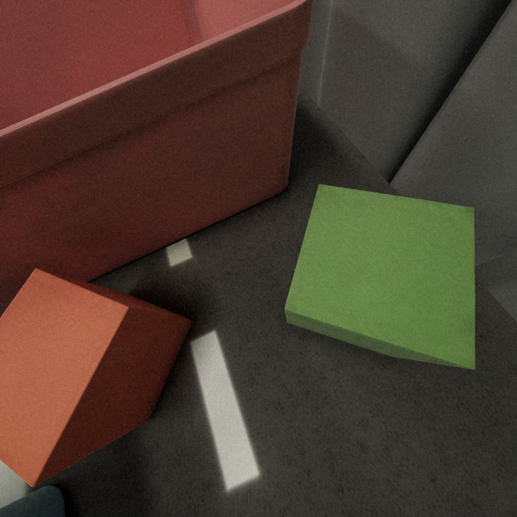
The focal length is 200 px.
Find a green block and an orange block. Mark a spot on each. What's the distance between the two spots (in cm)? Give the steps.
Green block: pixel (404, 286), depth: about 7.3 cm
Orange block: pixel (102, 390), depth: about 8.4 cm
Gap in the image plane: about 12.5 cm
Depth gap = 8.4 - 7.3 = 1.1 cm
Total distance = sqrt(gap in the image plane^2 + depth gap^2) = sqrt(12.5^2 + 1.1^2) = 12.5 cm
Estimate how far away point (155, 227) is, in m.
0.139
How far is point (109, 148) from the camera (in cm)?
8.4
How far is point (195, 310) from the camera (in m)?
0.144
